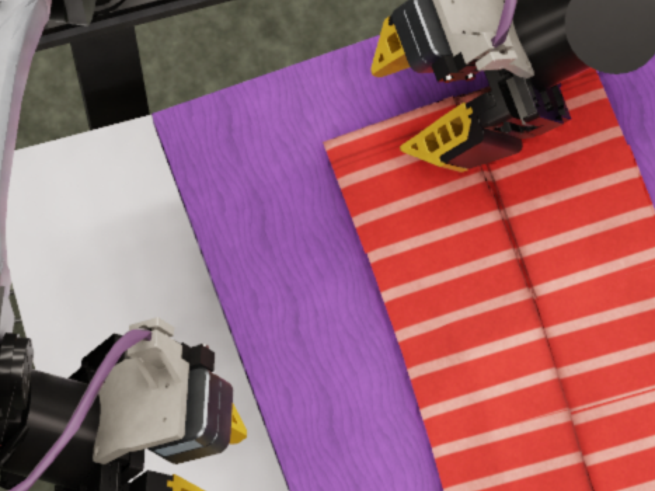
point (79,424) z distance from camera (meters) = 2.03
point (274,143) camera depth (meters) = 2.42
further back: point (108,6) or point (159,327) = point (108,6)
